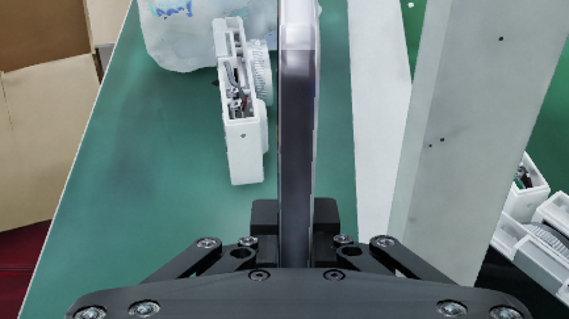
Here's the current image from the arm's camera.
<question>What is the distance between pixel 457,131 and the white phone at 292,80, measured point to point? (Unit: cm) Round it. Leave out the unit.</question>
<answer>12</answer>
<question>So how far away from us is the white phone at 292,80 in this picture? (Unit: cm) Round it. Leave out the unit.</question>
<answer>13</answer>
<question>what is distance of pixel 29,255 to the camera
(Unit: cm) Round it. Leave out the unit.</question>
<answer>76</answer>
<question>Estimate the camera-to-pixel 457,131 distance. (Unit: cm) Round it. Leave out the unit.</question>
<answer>23</answer>
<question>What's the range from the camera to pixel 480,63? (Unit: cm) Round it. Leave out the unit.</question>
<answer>21</answer>
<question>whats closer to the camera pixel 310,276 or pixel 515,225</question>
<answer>pixel 310,276</answer>
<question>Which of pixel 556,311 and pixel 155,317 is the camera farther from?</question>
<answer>pixel 556,311</answer>
